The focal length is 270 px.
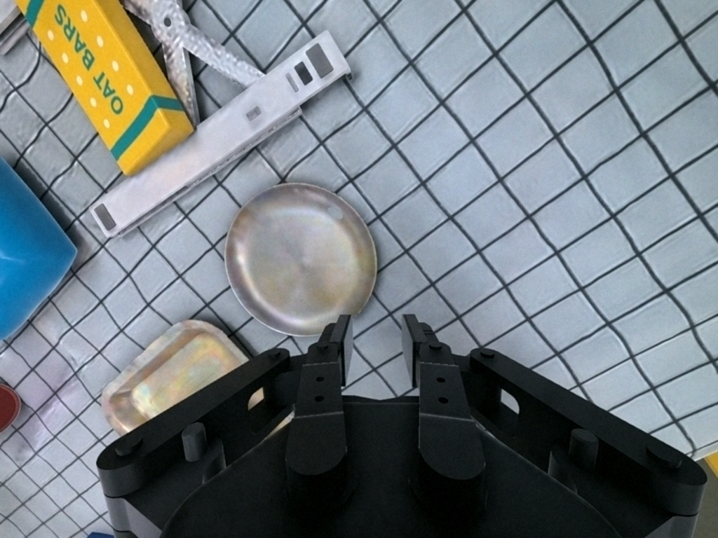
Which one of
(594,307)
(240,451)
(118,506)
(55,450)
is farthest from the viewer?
(55,450)

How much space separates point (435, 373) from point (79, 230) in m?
0.365

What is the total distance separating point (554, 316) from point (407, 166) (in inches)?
7.11

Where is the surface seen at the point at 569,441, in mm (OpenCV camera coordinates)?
(54, 45, 70)

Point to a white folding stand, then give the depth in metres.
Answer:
(255,120), 0.213 metres

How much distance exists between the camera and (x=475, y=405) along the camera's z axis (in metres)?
0.101

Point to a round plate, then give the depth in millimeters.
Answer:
(310,279), 251 millimeters

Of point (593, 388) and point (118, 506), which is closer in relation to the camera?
point (118, 506)

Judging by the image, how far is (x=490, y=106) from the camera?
205 millimetres

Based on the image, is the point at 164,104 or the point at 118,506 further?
the point at 164,104

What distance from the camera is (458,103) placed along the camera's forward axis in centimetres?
20.8

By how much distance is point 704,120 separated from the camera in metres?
0.191

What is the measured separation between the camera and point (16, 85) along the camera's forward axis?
0.813ft

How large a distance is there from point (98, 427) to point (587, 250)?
54.4 centimetres

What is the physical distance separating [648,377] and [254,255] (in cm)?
36.3

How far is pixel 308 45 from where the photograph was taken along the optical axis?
197mm

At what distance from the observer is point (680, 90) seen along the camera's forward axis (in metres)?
0.190

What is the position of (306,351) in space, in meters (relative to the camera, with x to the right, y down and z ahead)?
(-0.052, 0.081, 0.267)

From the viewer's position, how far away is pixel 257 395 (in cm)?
28.2
